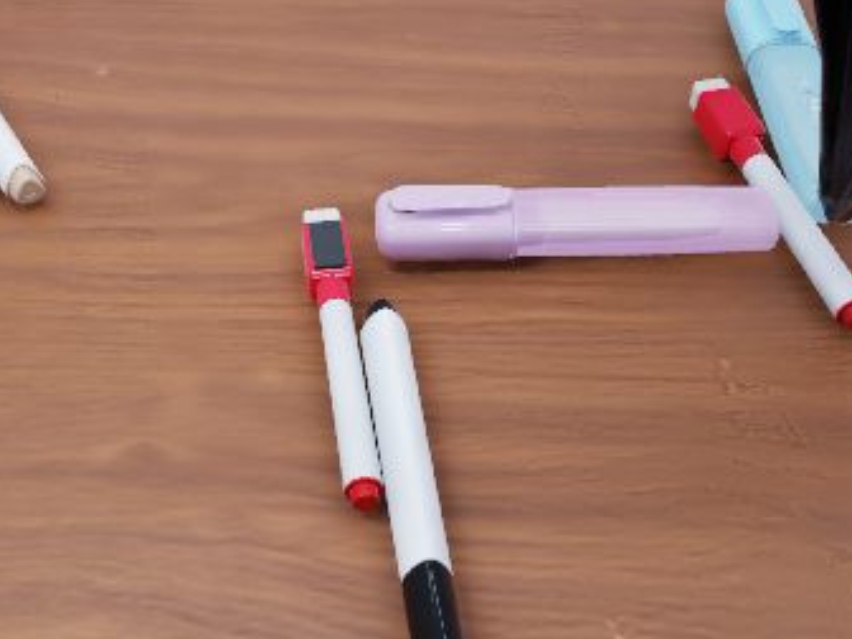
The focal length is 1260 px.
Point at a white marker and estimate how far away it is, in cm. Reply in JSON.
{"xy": [840, 305], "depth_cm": 35.8}
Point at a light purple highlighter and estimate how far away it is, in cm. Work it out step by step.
Pixel: (581, 234)
Edge pixels: (512, 223), (777, 217)
Apparent size = sqrt((777 - 512)**2 + (223 - 217)**2) = 265 px
True size ~ 7.9 cm
Distance from the camera = focal length * true size / apparent size = 1260 * 7.9 / 265 = 37.6 cm
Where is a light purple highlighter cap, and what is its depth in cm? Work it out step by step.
Pixel: (477, 232)
Edge pixels: (375, 223), (511, 223)
Apparent size = 511 - 375 = 136 px
True size ~ 4.0 cm
Distance from the camera = focal length * true size / apparent size = 1260 * 4.0 / 136 = 37.1 cm
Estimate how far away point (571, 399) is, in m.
0.350
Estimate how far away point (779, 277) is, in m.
0.378
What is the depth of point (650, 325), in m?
0.367
